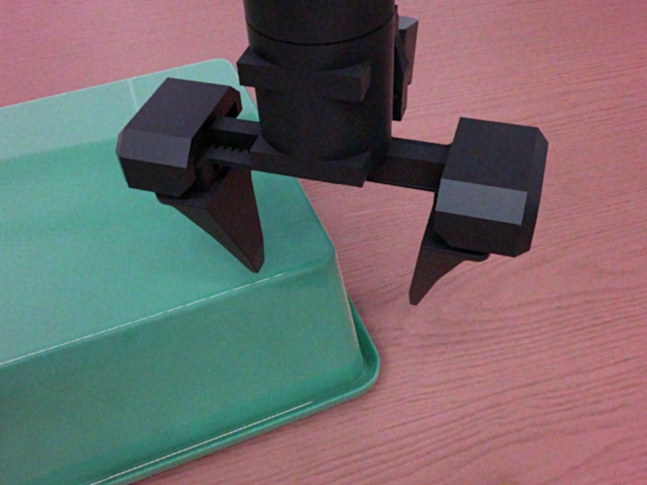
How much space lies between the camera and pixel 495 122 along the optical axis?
30.1 centimetres

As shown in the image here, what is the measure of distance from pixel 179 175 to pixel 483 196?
131 millimetres

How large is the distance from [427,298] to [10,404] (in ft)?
1.033

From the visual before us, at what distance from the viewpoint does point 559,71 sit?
774 millimetres

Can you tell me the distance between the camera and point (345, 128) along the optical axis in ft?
0.891

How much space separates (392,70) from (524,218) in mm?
78

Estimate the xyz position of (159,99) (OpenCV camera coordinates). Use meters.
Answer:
(-0.077, -0.067, 0.327)

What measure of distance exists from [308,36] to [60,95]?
14.07 inches

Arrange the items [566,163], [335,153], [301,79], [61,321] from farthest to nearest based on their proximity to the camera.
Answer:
1. [566,163]
2. [61,321]
3. [335,153]
4. [301,79]

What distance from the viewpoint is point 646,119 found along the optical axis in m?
0.717

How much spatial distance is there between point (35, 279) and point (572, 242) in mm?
430

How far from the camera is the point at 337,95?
256 millimetres

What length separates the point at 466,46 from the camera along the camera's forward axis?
31.80 inches

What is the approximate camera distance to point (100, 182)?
1.549 feet

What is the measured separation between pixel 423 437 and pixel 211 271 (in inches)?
7.55

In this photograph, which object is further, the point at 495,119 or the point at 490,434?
the point at 495,119

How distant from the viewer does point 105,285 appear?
41.3cm

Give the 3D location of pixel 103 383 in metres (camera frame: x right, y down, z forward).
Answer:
(-0.130, 0.083, 0.413)

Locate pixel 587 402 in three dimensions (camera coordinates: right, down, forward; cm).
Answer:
(18.9, 11.5, 50.2)

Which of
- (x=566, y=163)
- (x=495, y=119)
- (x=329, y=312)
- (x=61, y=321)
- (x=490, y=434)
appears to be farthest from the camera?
(x=495, y=119)

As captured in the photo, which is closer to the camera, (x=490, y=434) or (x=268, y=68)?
(x=268, y=68)

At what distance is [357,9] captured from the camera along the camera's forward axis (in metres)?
0.240

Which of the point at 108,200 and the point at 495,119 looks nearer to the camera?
the point at 108,200
